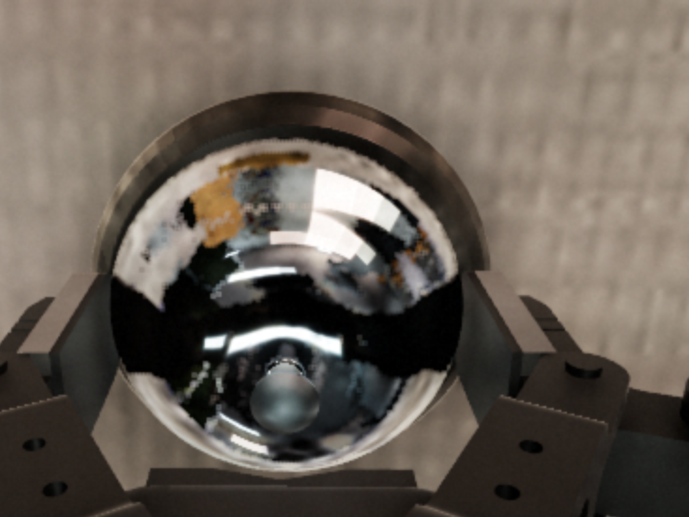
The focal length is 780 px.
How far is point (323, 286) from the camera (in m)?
0.125
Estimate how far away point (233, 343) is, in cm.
12.8
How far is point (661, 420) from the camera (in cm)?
10.5
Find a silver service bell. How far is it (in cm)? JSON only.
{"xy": [295, 237], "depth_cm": 12.7}
